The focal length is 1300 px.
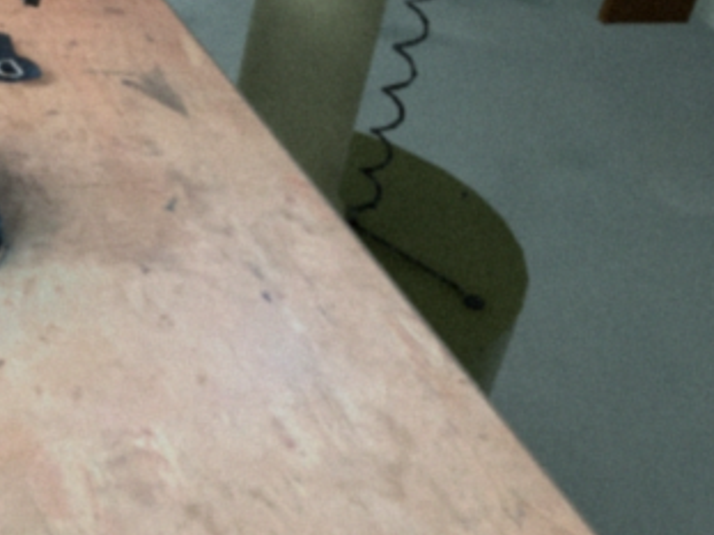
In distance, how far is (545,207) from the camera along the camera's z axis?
258.5 centimetres

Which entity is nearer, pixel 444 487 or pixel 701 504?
pixel 444 487

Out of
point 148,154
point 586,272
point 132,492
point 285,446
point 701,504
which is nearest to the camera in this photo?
point 132,492

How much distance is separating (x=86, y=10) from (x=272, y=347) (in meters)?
0.463

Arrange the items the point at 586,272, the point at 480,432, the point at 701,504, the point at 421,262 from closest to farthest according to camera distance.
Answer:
the point at 480,432, the point at 421,262, the point at 701,504, the point at 586,272

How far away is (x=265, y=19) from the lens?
1.510m

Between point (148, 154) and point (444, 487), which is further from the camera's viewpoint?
point (148, 154)

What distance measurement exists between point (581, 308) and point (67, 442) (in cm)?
170.7

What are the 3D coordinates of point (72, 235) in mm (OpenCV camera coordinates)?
(-189, -21, 859)

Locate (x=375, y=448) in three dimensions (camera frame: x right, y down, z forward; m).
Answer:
(0.011, 0.105, 0.758)

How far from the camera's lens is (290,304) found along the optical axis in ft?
2.799

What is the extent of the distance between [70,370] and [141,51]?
42.1 cm

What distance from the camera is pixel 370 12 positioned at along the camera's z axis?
4.917ft

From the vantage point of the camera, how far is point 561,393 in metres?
2.102

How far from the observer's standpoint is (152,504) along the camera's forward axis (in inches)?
26.90

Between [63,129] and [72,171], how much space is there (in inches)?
2.24

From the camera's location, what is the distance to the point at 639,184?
9.056ft

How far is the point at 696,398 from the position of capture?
217.9cm

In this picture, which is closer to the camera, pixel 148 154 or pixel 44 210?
pixel 44 210

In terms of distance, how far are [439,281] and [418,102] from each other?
1.238 metres

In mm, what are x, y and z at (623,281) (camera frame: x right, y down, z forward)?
(496, 25, 2427)

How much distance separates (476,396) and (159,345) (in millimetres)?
200

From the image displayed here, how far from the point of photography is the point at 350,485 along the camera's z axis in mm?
729
